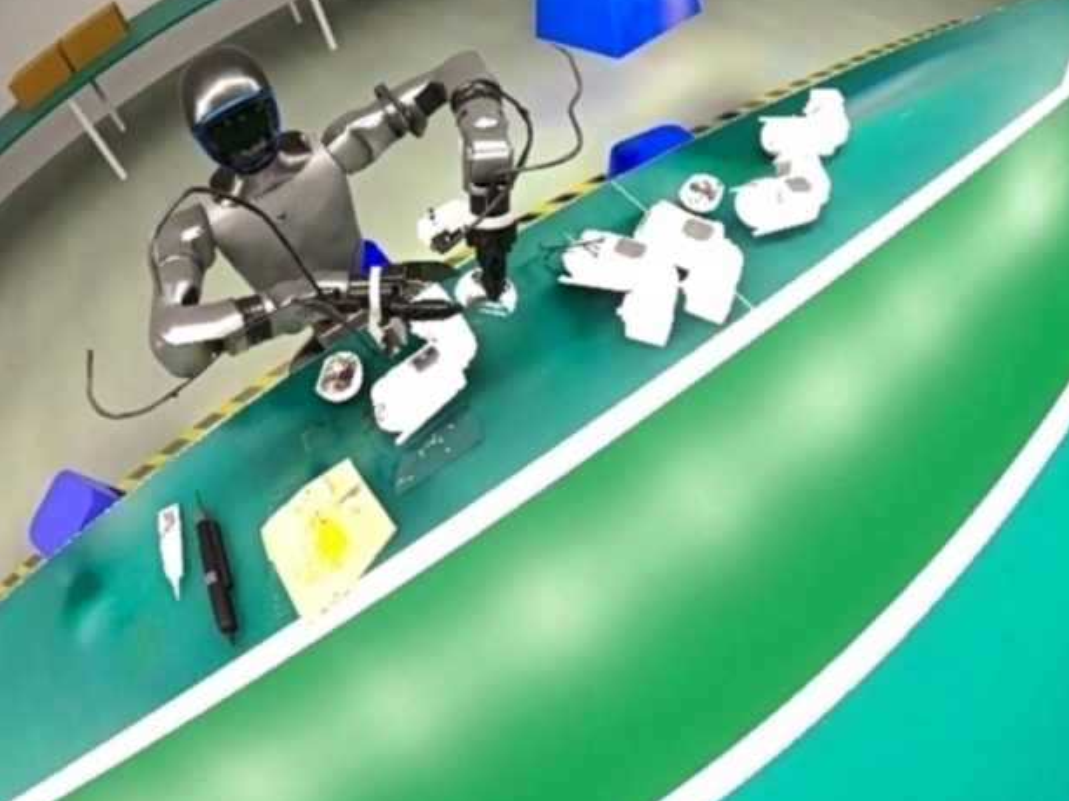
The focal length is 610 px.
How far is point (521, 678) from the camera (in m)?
0.664
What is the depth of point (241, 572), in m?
0.781
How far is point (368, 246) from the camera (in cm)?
144.6
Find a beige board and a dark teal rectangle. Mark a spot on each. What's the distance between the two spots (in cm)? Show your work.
Beige board: pixel (352, 528), depth ≈ 78.8 cm
Dark teal rectangle: pixel (411, 457), depth ≈ 83.5 cm
Offset in the image plane ≈ 12.2 cm
Depth offset = 83.5 - 78.8 = 4.7 cm
Total distance = √(offset in the image plane² + depth offset²) = √(12.2² + 4.7²) = 13.1 cm
